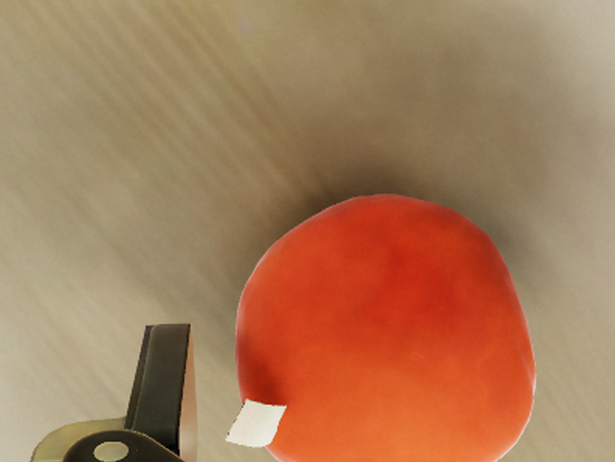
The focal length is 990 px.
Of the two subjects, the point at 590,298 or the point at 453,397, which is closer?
the point at 453,397

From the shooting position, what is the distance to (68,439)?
0.420 feet

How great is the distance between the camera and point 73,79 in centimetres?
17.2

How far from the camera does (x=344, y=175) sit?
0.186 m

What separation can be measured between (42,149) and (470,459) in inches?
3.61

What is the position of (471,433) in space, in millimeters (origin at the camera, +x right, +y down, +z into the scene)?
(25, 31, 154)

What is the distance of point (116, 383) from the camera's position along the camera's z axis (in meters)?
0.205

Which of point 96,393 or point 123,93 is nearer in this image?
point 123,93

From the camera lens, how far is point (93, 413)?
0.683 feet

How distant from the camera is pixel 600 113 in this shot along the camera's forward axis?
184 mm

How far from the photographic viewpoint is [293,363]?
0.505ft

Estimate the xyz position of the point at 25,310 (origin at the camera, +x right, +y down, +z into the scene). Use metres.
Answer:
(-0.056, 0.016, 0.194)

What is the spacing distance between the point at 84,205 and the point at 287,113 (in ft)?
0.138

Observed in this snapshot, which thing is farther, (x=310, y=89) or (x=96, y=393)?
(x=96, y=393)

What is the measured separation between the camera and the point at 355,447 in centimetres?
15.4

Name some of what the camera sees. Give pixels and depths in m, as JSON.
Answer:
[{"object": "red tomato toy", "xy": [324, 344], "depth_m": 0.152}]

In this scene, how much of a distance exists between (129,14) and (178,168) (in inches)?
1.19
